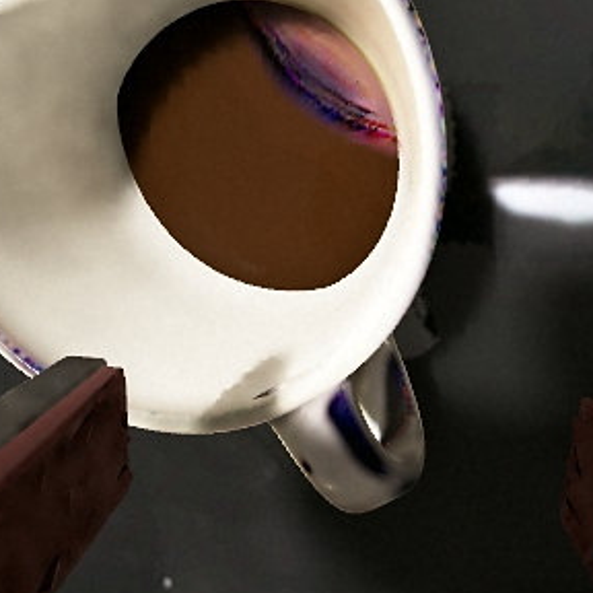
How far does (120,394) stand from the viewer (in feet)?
0.23

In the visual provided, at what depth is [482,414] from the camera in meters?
0.15

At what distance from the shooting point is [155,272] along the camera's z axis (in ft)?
0.48

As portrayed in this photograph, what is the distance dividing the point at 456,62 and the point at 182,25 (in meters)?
0.06

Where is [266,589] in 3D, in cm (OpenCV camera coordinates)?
(-0.9, 9.5, 18.8)

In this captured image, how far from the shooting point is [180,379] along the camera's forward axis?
0.11 m

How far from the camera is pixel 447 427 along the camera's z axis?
0.518ft

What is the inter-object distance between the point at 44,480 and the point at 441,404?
121 millimetres

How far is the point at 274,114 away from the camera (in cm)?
13.8

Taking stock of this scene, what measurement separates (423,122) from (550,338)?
87 mm

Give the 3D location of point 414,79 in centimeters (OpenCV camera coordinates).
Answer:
(1.6, -2.8, 7.9)

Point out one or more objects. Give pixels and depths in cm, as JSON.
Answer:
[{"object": "white mug", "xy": [186, 52], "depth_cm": 14.0}]

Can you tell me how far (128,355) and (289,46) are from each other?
7.4 cm

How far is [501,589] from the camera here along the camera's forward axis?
16.7 cm

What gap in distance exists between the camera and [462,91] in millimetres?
136
